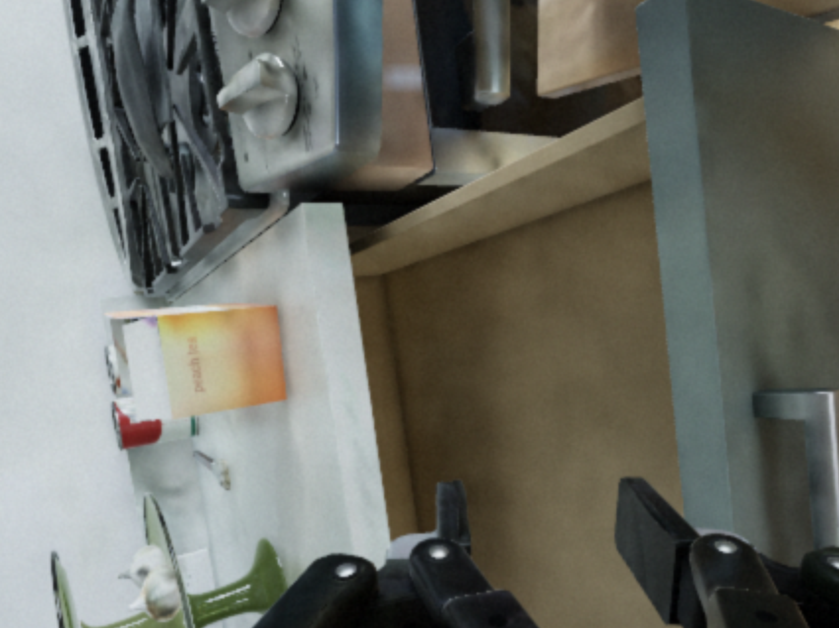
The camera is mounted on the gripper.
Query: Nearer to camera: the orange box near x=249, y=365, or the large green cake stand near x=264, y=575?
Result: the orange box
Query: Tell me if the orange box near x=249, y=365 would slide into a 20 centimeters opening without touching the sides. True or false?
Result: true
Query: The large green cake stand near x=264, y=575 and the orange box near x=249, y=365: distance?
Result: about 27.7 centimeters
